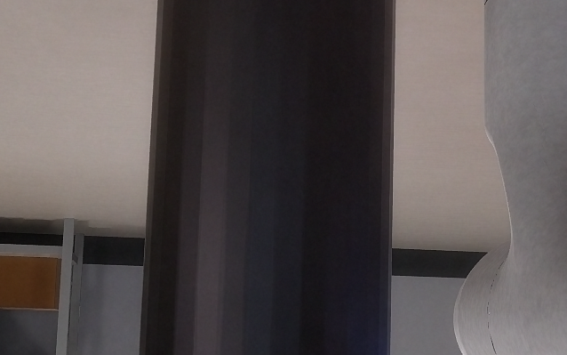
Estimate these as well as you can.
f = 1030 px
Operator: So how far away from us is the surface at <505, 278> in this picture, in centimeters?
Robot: 58.1 centimeters.
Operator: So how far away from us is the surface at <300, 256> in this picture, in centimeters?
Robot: 7.3 centimeters.
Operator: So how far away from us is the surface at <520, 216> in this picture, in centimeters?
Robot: 56.4 centimeters.
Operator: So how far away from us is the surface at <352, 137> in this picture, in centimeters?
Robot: 7.7 centimeters.
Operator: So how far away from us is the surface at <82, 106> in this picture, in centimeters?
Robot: 164.6 centimeters.
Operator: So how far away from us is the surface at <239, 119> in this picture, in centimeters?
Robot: 7.5 centimeters.
